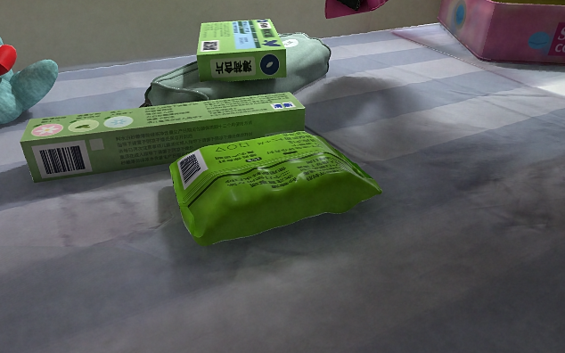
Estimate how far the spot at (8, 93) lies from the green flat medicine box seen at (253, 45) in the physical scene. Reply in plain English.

They're about 21 centimeters apart.

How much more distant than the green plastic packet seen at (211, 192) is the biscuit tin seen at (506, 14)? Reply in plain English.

The biscuit tin seen at (506, 14) is farther by 27 centimeters.

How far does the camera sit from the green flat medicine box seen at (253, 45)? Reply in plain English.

Depth: 36 centimeters.

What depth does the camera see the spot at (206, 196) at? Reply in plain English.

Looks like 23 centimeters.

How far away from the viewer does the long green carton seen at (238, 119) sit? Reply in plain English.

It's about 30 centimeters away.

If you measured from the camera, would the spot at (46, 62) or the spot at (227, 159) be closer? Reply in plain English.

The spot at (227, 159) is the nearer one.

